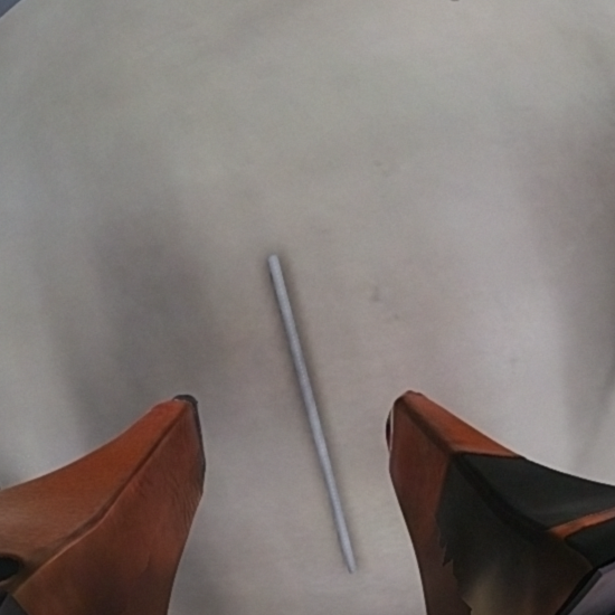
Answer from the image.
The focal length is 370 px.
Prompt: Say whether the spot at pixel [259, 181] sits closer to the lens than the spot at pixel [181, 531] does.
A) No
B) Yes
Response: A

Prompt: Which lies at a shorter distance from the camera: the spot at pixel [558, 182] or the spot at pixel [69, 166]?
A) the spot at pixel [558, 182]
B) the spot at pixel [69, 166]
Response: A

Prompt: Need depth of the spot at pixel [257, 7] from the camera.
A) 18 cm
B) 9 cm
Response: A

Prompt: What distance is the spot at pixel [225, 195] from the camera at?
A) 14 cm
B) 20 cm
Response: B

